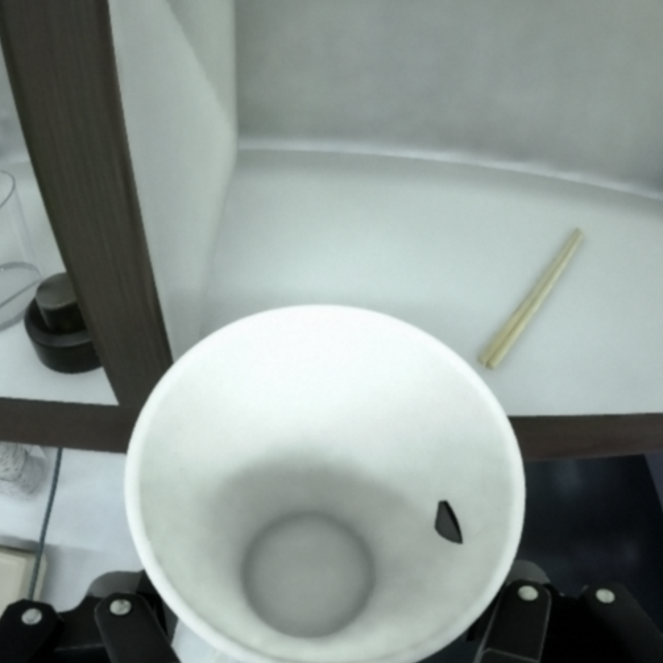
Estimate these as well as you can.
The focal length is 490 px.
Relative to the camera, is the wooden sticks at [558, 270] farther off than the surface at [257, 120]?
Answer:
No.
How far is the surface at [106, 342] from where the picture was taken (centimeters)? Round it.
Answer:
21cm.
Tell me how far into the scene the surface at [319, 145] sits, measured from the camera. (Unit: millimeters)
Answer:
463mm.
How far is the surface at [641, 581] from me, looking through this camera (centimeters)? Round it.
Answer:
39cm.
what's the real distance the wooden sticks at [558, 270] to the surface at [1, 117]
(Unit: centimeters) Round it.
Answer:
55cm.
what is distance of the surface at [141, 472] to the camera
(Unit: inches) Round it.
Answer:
4in.
